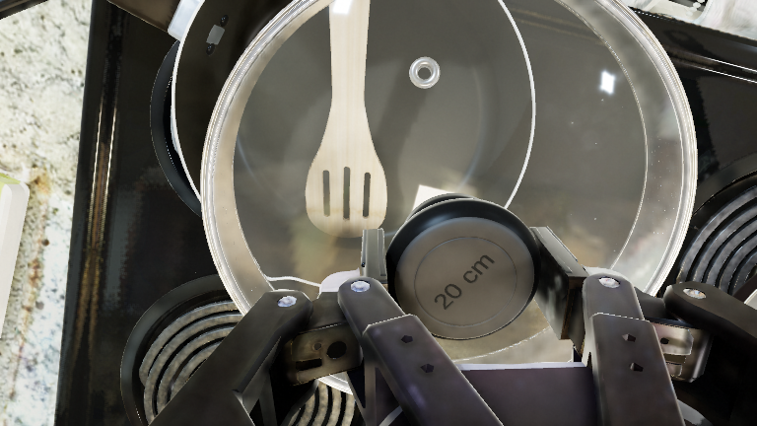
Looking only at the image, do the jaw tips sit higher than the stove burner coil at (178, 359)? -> Yes.
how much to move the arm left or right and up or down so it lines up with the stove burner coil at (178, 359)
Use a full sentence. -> Pointing the fingers straight at the stove burner coil at (178, 359) calls for a shift of 19.8 centimeters left and 19.0 centimeters down.
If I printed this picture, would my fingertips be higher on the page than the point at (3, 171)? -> No.
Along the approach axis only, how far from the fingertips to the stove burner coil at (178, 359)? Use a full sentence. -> The approach-axis offset between the TCP and the stove burner coil at (178, 359) is 17.3 centimeters.
